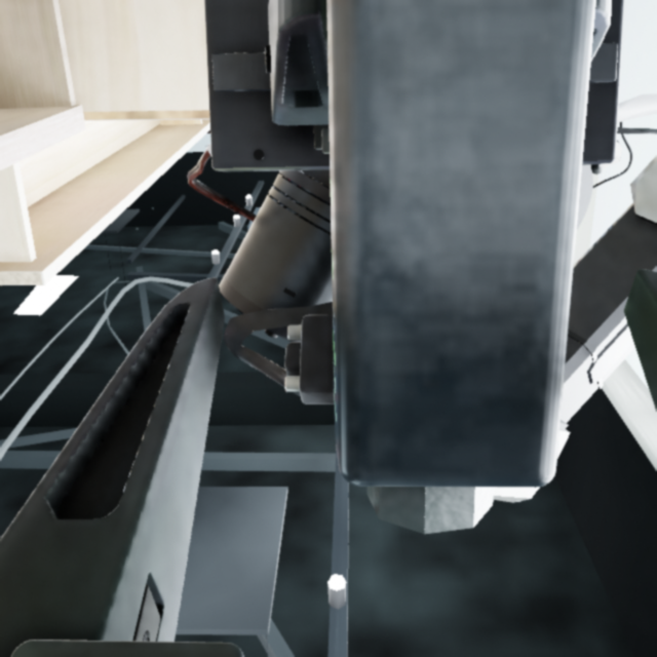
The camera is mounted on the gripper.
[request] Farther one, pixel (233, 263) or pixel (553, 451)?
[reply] pixel (233, 263)
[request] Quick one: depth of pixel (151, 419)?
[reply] It's roughly 93 millimetres from the lens.
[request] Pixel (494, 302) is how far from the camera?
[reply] About 101 millimetres.
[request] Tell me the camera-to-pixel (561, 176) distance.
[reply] Pixel (561, 176) sits about 96 millimetres away.
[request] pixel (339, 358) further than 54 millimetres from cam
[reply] Yes
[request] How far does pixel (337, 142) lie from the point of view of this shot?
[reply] Roughly 97 millimetres.
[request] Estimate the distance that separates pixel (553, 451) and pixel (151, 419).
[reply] 59 millimetres or so.
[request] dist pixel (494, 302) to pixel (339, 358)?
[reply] ~24 millimetres
